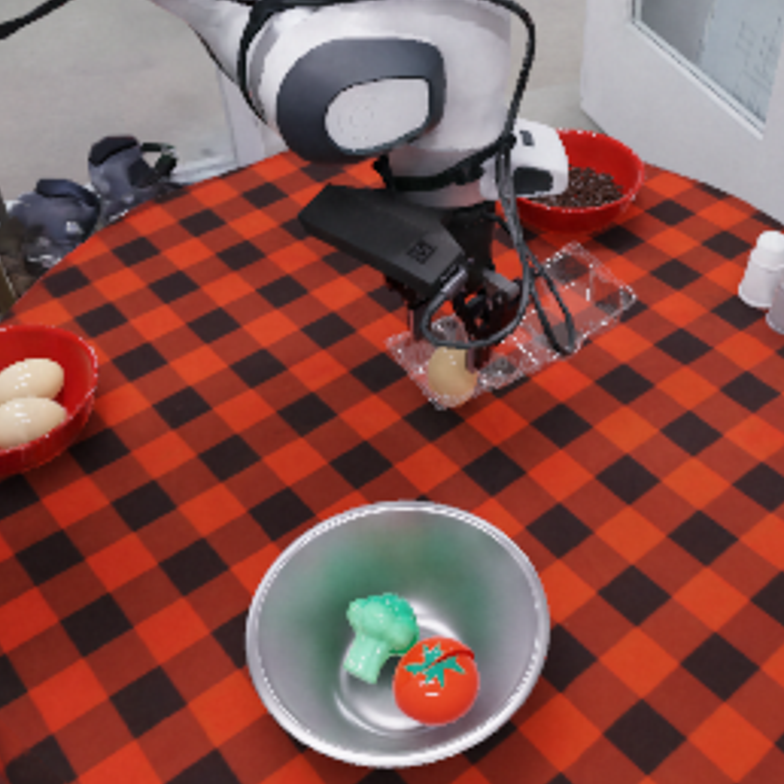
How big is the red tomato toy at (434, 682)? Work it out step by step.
Physical span: about 5.9 cm
Edge pixels: (404, 714), (467, 650)
Apparent span = sqrt((467 - 404)^2 + (714 - 650)^2) = 90 px
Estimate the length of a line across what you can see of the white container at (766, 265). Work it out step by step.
Physical span: about 7.7 cm
Edge pixels: (750, 303), (780, 234)
Apparent span = sqrt((780 - 750)^2 + (303 - 234)^2) = 75 px
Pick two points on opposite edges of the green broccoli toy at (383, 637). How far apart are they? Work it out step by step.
Physical span: about 4.5 cm
Edge pixels: (355, 636), (419, 640)
Apparent span = sqrt((419 - 355)^2 + (640 - 636)^2) = 64 px
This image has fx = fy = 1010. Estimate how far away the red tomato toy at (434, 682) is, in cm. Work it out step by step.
Depth = focal length * physical span / apparent span = 1010 * 5.9 / 90 = 66.2 cm
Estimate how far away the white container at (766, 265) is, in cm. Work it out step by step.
Depth = focal length * physical span / apparent span = 1010 * 7.7 / 75 = 103.7 cm
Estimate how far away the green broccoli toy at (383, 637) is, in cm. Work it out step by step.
Depth = focal length * physical span / apparent span = 1010 * 4.5 / 64 = 71.0 cm
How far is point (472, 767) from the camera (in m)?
0.674
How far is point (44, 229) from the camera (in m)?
2.204
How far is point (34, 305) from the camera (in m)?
1.023
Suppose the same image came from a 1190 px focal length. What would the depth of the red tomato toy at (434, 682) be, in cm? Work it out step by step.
Depth = focal length * physical span / apparent span = 1190 * 5.9 / 90 = 78.0 cm
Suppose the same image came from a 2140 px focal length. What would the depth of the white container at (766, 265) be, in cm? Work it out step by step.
Depth = focal length * physical span / apparent span = 2140 * 7.7 / 75 = 219.7 cm
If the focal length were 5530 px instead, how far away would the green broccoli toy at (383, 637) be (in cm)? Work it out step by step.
Depth = focal length * physical span / apparent span = 5530 * 4.5 / 64 = 388.8 cm
